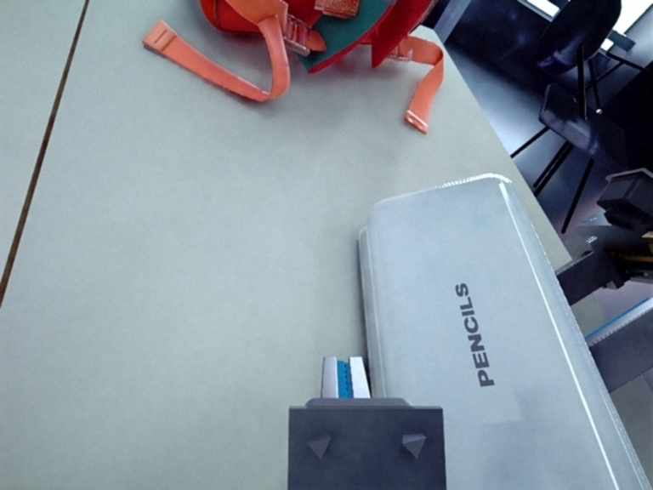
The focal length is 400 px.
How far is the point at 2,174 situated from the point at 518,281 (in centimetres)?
25.7

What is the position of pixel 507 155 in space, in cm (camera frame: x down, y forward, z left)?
(-9.6, 42.9, -19.4)

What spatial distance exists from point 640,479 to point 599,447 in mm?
14

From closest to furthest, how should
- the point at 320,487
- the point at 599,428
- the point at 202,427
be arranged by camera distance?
1. the point at 320,487
2. the point at 599,428
3. the point at 202,427

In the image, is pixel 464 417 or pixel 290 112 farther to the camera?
pixel 290 112

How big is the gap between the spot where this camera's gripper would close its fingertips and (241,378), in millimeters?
48

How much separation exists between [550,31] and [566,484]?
1.580 metres

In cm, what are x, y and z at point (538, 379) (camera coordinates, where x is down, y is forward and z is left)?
(5.5, 16.2, -8.6)

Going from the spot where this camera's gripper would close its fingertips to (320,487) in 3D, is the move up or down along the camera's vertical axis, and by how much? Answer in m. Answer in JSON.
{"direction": "up", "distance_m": 0.018}

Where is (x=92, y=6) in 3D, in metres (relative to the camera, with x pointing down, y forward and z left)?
(-0.181, 0.303, 0.177)

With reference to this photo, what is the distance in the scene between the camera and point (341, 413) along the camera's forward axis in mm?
70

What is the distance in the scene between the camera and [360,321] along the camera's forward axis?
0.232 metres

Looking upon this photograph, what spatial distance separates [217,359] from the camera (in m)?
0.188

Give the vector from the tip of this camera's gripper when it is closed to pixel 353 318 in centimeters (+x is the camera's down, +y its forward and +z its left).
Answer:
(-1.7, 5.7, -0.9)

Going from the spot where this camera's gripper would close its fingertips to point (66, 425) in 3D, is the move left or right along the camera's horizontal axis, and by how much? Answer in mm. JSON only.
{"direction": "left", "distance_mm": 106}

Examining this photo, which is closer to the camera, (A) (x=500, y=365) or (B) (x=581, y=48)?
(A) (x=500, y=365)

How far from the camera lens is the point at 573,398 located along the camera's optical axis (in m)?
0.154

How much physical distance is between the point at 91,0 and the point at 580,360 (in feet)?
1.295

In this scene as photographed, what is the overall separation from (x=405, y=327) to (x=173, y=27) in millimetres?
303

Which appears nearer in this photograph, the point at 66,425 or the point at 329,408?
the point at 329,408

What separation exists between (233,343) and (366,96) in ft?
0.922

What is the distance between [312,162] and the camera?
11.71 inches

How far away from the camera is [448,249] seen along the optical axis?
21.2 centimetres

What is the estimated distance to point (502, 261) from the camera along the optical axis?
19.8 centimetres

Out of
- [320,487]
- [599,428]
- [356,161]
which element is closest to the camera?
[320,487]

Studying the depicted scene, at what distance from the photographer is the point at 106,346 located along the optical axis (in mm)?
173

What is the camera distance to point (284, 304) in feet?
0.718
